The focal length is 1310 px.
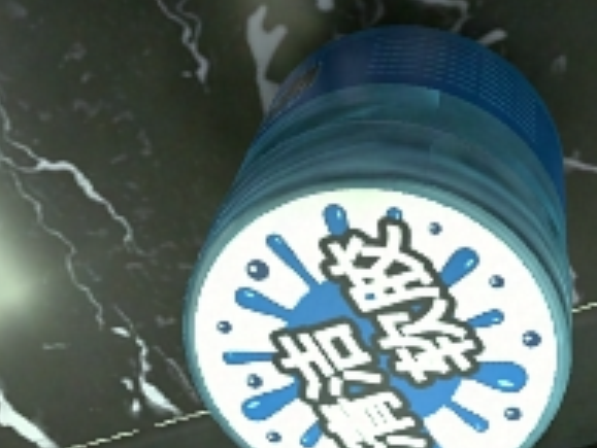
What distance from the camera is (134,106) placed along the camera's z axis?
27.7 centimetres

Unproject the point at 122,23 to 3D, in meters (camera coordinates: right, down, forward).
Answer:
(-0.035, -0.040, 0.268)

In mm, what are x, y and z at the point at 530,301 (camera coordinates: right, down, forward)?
(36, 12, 200)

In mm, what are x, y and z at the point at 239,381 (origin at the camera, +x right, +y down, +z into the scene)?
(-9, 26, 215)

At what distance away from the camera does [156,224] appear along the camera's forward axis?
28.9cm

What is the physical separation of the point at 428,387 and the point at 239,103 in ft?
0.29

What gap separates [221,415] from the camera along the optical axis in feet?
0.72

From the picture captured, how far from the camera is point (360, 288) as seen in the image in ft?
0.67

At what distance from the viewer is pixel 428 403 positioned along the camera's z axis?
211 mm

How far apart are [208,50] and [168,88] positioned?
0.040 feet

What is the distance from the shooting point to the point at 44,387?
1.032 ft

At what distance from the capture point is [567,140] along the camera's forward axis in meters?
0.26

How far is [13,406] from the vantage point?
12.54 inches

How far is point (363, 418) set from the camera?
21.5 centimetres

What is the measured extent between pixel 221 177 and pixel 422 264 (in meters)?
0.09
